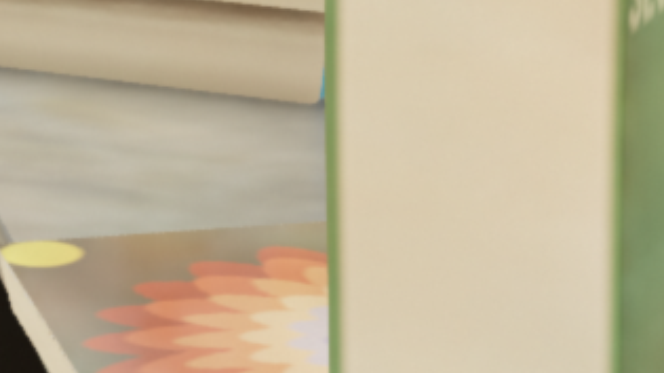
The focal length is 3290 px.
(1) Order the point at (x=194, y=283) and the point at (x=258, y=13) by distance to the camera: which is closest?
Solution: point at (x=194, y=283)
(2) how far away is the point at (x=612, y=142) from the camera in this shot
Report lengths in cm.
Solution: 51.4
(3) Which lies at the greater depth: the point at (x=194, y=367) or the point at (x=536, y=342)?
Solution: point at (x=194, y=367)
(4) Give me the depth of the point at (x=544, y=281). Report lengths in cm.
Solution: 52.8
(5) Measure the point at (x=536, y=342) to the point at (x=612, y=142), straight line. Report lengths in cm.
Solution: 3.8
(6) distance from the point at (x=258, y=13) to the point at (x=544, y=281), in cm?
Solution: 48.4
(7) depth from camera for the point at (x=608, y=338)
Report lengths in cm.
Solution: 52.5
